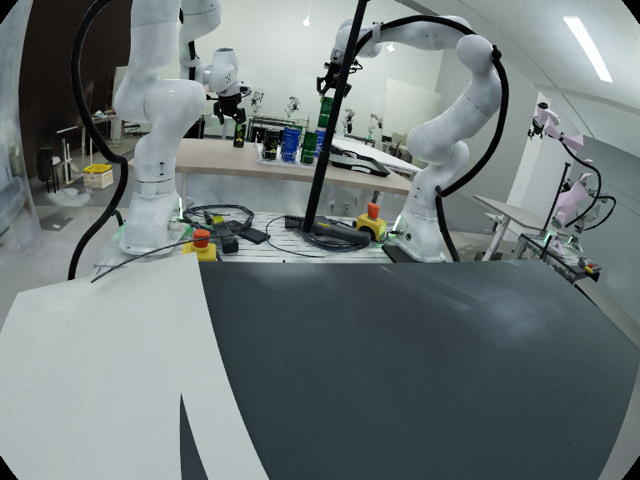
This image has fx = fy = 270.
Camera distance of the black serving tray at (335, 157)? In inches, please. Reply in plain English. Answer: Close to 52.1 inches.
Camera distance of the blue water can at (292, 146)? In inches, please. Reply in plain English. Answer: Close to 36.7 inches.
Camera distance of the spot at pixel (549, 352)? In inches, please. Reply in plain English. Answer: Close to 14.1 inches.
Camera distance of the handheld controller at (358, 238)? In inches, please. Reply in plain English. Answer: Close to 30.8 inches.
